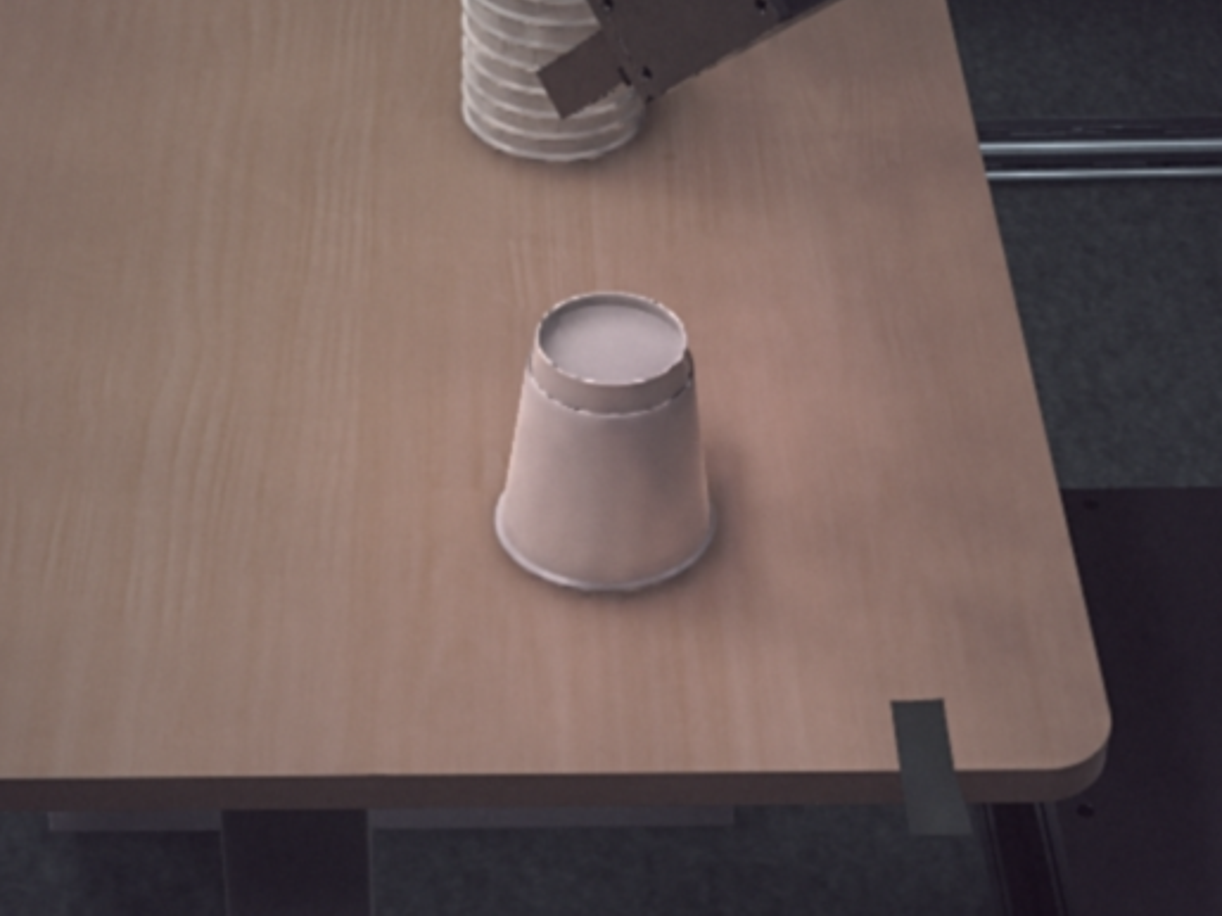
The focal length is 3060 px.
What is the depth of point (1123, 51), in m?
2.967
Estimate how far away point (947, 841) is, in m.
2.135
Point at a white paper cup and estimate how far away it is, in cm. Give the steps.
Pixel: (606, 504)
Endpoints: (590, 590), (652, 299)
Size in the image = √((652 - 590)² + (590 - 299)²) = 298 px
Physical size ≈ 11.6 cm
Distance from the camera = focal length × physical size / size in the image = 3060 × 11.6 / 298 = 119.1 cm
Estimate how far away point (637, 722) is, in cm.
114.6
